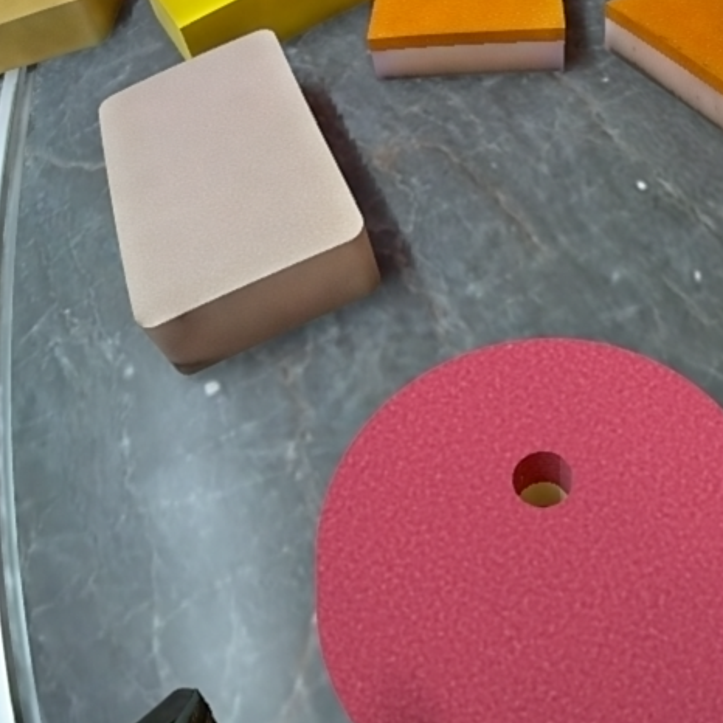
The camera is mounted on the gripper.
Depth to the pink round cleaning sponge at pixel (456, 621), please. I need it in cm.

14.6 cm

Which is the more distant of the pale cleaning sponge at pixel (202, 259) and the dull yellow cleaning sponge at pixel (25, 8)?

the dull yellow cleaning sponge

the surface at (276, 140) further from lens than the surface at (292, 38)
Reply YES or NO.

NO

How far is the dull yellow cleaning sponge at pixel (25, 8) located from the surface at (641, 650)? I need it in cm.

36.0 cm

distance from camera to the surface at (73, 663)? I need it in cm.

19.7 cm

